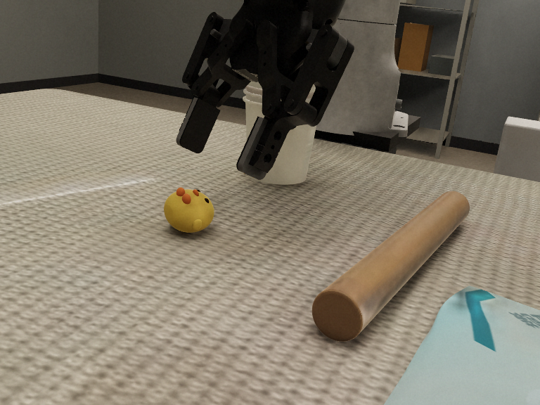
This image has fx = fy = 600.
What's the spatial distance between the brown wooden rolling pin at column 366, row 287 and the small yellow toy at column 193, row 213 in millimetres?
149
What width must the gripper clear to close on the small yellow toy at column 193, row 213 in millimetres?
34
